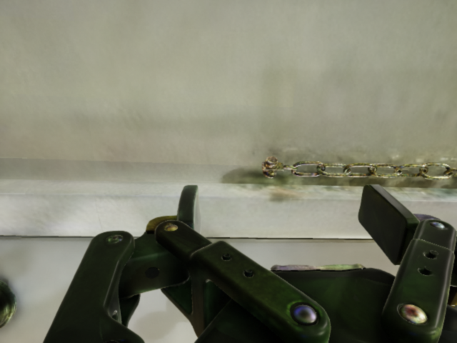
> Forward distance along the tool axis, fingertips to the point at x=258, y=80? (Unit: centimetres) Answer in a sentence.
Measured along the approach axis, the fingertips are short of the point at x=258, y=80 by 5.7 centimetres.
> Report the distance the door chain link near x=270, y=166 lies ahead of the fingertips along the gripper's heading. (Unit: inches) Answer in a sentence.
In the pointing direction, the distance still to close between the jaws and the door chain link near x=270, y=166 is 1.8 inches.
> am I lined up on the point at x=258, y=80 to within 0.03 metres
nope
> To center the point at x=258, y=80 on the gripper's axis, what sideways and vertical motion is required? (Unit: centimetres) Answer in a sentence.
To center the point at x=258, y=80 on the tool axis, the gripper moves 0.5 centimetres to the left and 5.2 centimetres up.
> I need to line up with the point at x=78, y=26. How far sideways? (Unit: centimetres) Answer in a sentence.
The left/right gap between the gripper fingers and the point at x=78, y=26 measures 11.2 centimetres to the left.
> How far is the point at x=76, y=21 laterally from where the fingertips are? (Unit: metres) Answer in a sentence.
The off-center distance of the point at x=76, y=21 from the gripper centerline is 0.113 metres to the left.
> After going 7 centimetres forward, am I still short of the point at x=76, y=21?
nope
